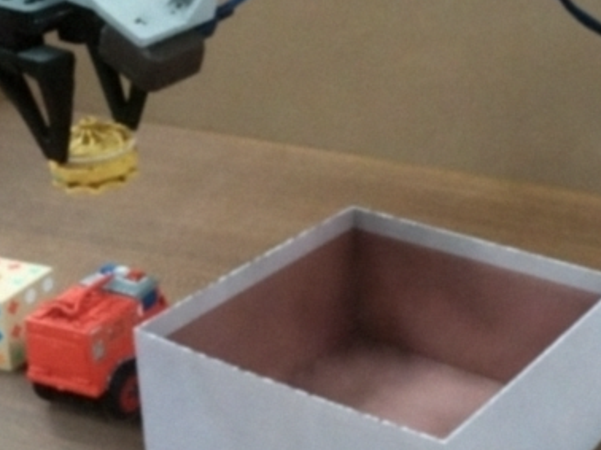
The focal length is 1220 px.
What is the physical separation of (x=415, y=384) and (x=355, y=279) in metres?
0.082

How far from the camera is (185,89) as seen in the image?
118.0 centimetres

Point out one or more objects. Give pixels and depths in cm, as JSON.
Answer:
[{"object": "small yellow round toy", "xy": [91, 151], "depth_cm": 71.4}, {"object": "patterned cube", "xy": [5, 290], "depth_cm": 77.9}]

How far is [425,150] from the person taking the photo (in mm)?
1073

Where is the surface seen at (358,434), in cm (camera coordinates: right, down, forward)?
(2.7, 9.4, 55.7)

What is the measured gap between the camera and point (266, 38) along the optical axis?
111.3 centimetres

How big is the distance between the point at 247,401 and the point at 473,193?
46.6 cm

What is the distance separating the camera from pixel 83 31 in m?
0.658

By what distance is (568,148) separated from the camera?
1.002 meters

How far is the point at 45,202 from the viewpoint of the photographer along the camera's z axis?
104.0 centimetres

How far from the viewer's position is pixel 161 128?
120.2 centimetres

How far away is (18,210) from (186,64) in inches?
16.99

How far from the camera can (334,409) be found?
561 mm

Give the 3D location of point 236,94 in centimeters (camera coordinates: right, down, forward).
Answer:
(-6.0, -12.3, 115.3)

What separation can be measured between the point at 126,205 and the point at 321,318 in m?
0.311
